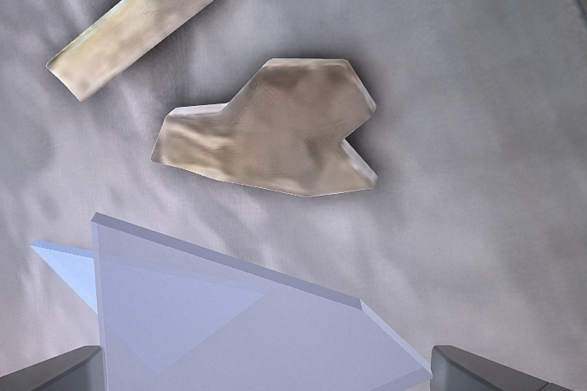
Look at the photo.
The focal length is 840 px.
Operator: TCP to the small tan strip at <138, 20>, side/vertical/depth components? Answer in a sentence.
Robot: To touch the small tan strip at <138, 20>, the robot must shift its gripper 3.4 cm to the left, 6.2 cm up and 5.5 cm forward.
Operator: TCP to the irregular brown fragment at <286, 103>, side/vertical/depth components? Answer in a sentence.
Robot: To touch the irregular brown fragment at <286, 103>, the robot must shift its gripper 0.2 cm to the right, 4.4 cm up and 4.5 cm forward.
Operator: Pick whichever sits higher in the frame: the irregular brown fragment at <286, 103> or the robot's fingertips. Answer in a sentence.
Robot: The irregular brown fragment at <286, 103> is higher in the frame.
